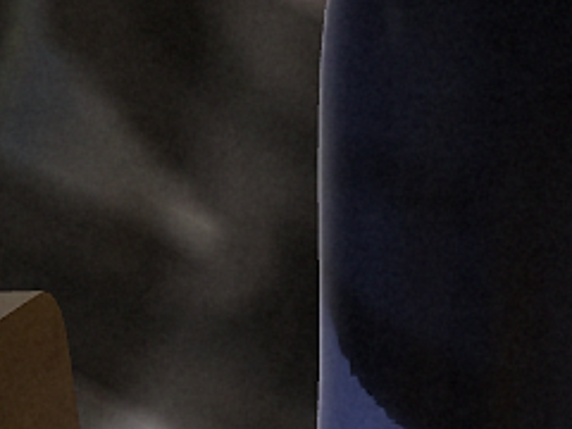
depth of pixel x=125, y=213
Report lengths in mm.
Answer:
Its depth is about 123 millimetres.
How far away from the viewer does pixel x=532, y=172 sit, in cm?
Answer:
Approximately 8.9 centimetres.
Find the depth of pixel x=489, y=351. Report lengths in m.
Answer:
That's 0.090 metres.
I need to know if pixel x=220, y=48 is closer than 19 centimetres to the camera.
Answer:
Yes.
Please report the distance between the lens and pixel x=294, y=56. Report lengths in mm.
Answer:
Roughly 114 millimetres.
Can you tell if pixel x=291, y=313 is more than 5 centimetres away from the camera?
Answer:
Yes.
